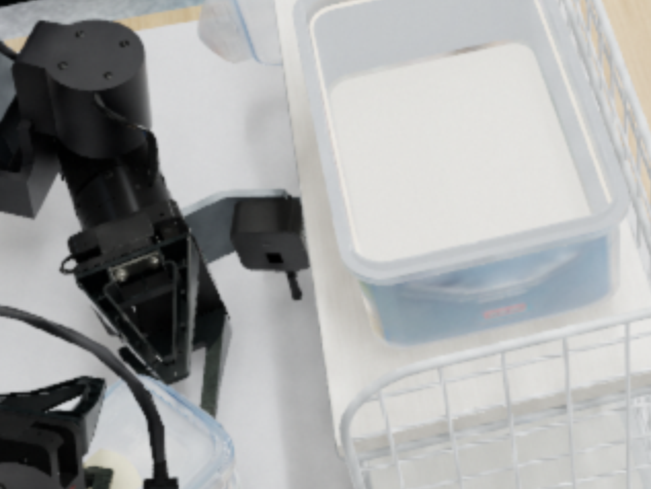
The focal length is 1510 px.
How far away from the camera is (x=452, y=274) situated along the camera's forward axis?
24.71 inches

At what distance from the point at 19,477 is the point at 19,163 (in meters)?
0.348

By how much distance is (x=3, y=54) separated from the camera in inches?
35.63

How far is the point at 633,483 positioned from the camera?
812mm

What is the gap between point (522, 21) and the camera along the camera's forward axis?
2.518ft

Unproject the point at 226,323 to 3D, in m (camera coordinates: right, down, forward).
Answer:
(-0.059, 0.047, 0.920)

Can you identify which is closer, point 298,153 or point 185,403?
point 298,153

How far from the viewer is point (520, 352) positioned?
65.4 cm

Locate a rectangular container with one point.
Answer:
(432, 175)

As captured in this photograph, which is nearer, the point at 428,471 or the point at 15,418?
the point at 15,418

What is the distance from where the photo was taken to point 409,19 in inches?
29.99

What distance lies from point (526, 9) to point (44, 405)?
31.7 cm

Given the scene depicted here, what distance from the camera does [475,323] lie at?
2.151ft

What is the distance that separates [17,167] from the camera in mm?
939

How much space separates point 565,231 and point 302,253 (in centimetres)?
28.9

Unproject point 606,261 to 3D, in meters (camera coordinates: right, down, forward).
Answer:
(0.120, 0.007, 0.639)

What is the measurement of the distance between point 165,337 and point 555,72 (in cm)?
31.6
